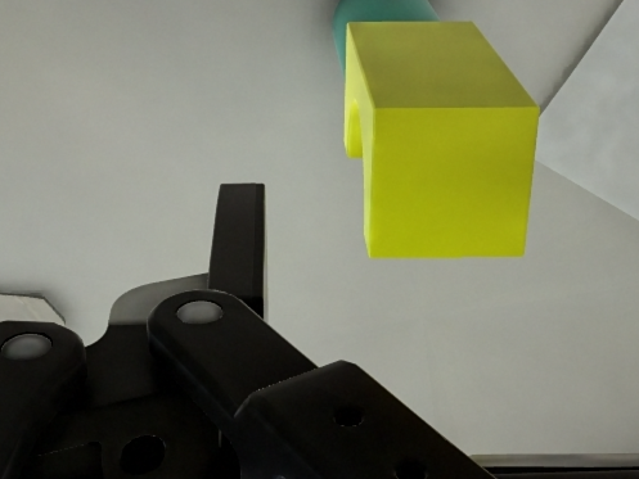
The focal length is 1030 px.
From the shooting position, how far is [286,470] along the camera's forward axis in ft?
0.296

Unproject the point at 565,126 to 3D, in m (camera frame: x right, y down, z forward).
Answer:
(0.073, -0.034, 0.308)

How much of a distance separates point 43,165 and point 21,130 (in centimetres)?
1.2

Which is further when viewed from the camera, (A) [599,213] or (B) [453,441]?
(B) [453,441]

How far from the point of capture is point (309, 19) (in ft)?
0.954

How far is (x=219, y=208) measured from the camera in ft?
0.480

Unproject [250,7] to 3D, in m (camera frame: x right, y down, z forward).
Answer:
(-0.019, -0.065, 0.288)

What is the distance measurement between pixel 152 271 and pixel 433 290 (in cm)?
9.0

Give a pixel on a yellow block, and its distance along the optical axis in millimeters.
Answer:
(469,179), 183 millimeters

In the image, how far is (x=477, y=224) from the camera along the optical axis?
0.615 feet

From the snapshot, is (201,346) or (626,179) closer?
(201,346)

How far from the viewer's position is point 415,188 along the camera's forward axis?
0.184 meters

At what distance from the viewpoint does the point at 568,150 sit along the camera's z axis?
12.28 inches

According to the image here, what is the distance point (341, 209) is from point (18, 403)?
222 mm

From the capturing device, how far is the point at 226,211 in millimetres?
145

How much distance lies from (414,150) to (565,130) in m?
0.141

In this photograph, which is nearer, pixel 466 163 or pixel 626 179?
pixel 466 163

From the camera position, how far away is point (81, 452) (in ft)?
0.370
